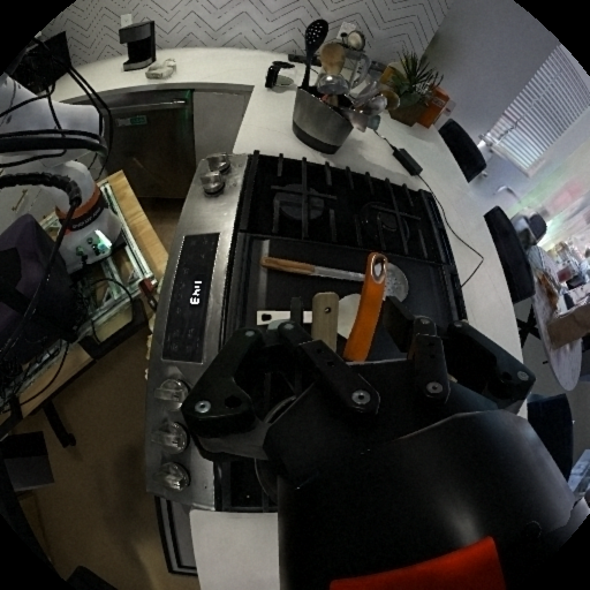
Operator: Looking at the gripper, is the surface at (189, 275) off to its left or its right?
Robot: left
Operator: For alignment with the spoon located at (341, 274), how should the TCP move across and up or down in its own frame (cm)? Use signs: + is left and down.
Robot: (-5.7, +6.8)
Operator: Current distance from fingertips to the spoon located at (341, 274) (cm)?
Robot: 30.5
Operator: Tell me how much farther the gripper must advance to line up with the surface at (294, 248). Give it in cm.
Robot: 31.8
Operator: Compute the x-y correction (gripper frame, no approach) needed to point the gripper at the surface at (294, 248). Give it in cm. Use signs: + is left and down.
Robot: (+3.1, +2.4)
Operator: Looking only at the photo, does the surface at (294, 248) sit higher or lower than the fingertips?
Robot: higher
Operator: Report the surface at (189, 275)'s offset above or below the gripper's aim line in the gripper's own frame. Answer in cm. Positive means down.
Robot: +6.1
